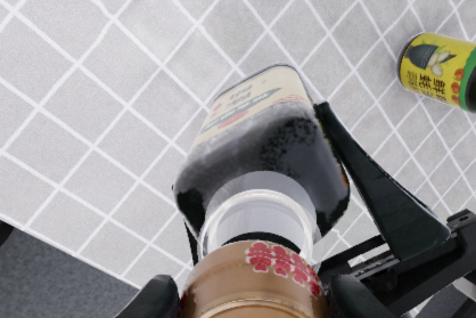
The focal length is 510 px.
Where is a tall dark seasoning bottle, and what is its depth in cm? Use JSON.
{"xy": [244, 166], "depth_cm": 16.7}
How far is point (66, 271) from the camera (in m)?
1.245
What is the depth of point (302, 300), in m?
0.100
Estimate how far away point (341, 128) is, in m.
0.207
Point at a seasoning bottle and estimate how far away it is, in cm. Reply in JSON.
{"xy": [437, 71], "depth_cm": 44.0}
